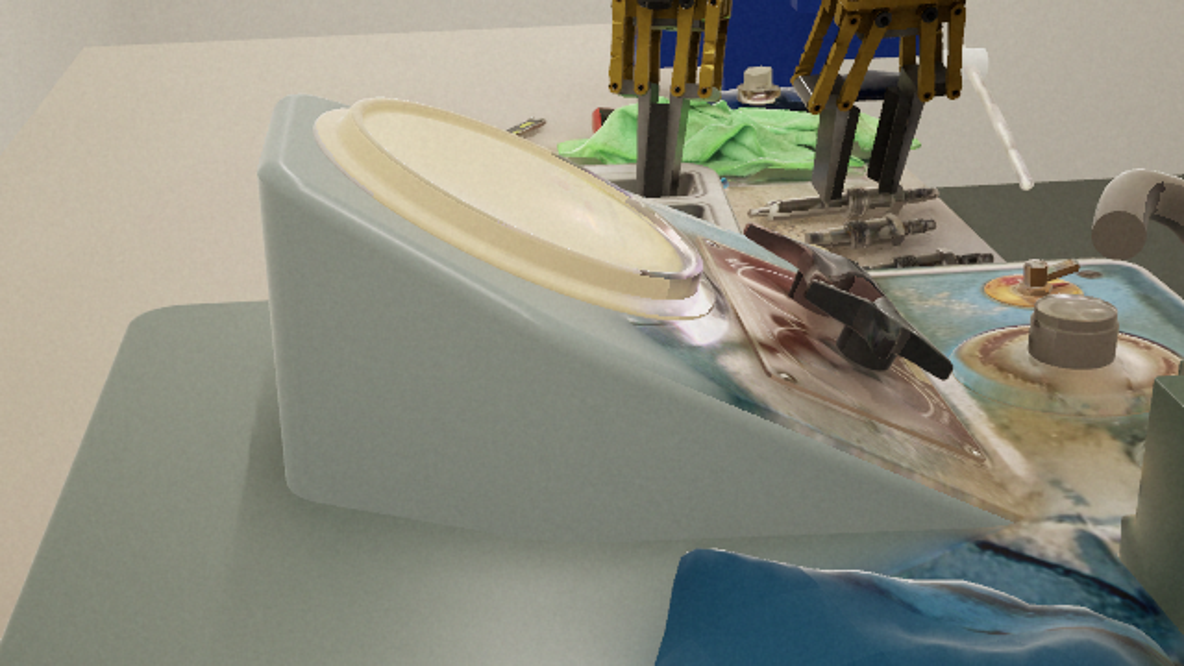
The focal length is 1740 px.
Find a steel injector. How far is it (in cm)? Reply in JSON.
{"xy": [868, 202], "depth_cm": 122.9}
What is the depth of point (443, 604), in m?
0.50
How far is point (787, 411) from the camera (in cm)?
53.1
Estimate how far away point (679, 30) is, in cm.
117.0
